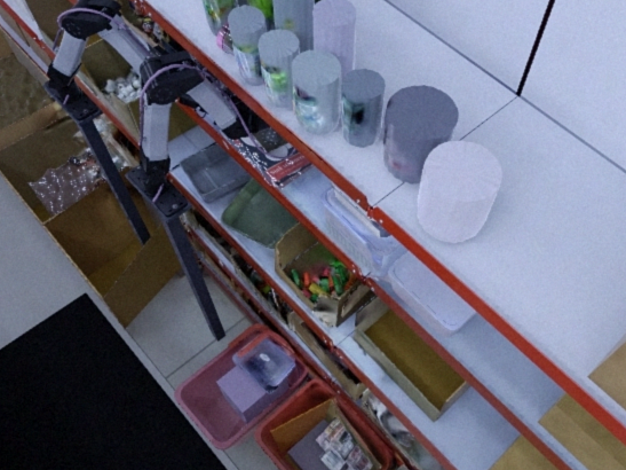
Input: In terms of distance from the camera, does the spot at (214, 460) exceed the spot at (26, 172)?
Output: no
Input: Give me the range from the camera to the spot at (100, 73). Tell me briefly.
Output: Depth: 2.27m.
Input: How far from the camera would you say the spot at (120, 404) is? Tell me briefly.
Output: Its depth is about 2.47m.
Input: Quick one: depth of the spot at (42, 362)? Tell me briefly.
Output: 2.58m from the camera.
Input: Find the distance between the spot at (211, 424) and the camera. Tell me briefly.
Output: The camera is 2.39m from the spot at (211, 424).
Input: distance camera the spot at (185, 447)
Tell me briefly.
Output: The camera is 2.37m from the spot at (185, 447).
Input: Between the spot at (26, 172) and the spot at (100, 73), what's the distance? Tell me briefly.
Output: Close to 0.83m.
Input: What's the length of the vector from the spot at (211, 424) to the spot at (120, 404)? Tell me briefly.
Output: I get 0.39m.
